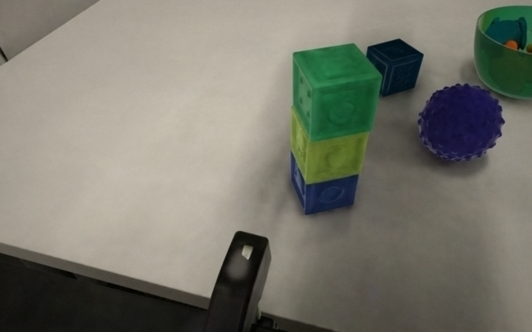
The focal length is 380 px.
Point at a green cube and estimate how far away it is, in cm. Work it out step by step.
Pixel: (349, 93)
Opposite edges: (330, 46), (344, 136)
Span in the image = sqrt((344 - 330)**2 + (136 - 46)**2) = 91 px
Real span ~ 7.4 cm
Distance from the camera = focal length * real span / span in the image = 380 * 7.4 / 91 = 30.9 cm
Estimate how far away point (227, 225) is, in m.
0.383
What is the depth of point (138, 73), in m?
0.605
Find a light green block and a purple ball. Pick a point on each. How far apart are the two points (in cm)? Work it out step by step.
Light green block: at (316, 155), depth ~ 32.5 cm
Purple ball: at (477, 114), depth ~ 37.5 cm
Gap in the image plane ~ 17.2 cm
Depth gap = 37.5 - 32.5 = 5.0 cm
Straight-line distance = sqrt(gap in the image plane**2 + depth gap**2) = sqrt(17.2**2 + 5.0**2) = 17.9 cm
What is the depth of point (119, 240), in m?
0.376
